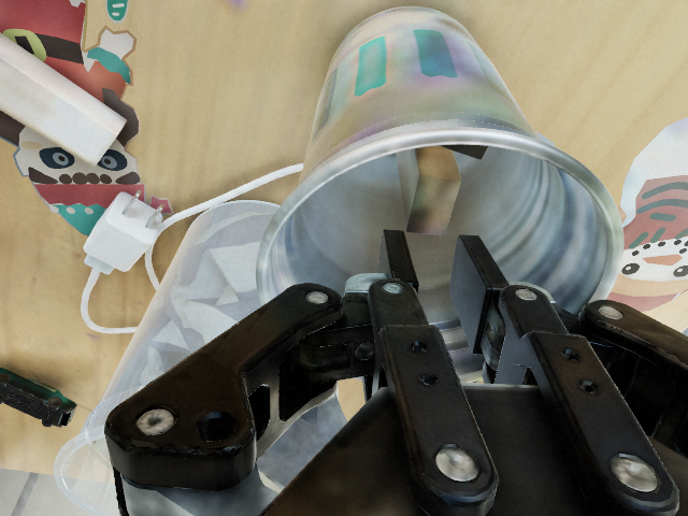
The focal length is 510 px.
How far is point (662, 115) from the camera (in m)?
0.234
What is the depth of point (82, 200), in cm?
27.3
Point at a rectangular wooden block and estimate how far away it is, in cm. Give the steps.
Position in the image: (25, 80)
Edge pixels: (29, 127), (64, 76)
Size in the image = sqrt((64 - 29)^2 + (127 - 76)^2) = 62 px
Real size ≈ 2.8 cm
Distance from the camera = focal length * real size / size in the image = 510 * 2.8 / 62 = 23.0 cm
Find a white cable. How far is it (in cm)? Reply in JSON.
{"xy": [253, 186], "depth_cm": 25.3}
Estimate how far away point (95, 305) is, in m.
0.332
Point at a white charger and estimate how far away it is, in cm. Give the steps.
Position in the image: (132, 224)
Edge pixels: (99, 219), (148, 248)
Size in the image = sqrt((148 - 99)^2 + (248 - 219)^2) = 57 px
Real size ≈ 2.8 cm
Distance from the camera = focal length * real size / size in the image = 510 * 2.8 / 57 = 25.1 cm
